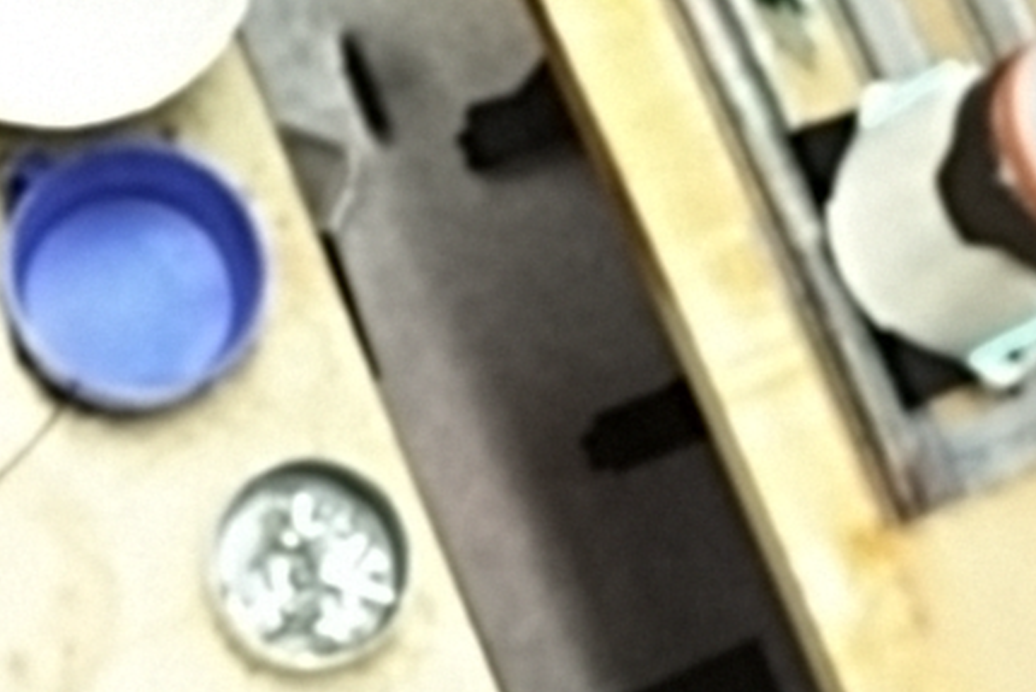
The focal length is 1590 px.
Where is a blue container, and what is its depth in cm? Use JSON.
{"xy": [121, 278], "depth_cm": 65.0}
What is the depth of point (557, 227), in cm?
178.3
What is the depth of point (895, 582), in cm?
86.6
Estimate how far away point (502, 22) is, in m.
1.829
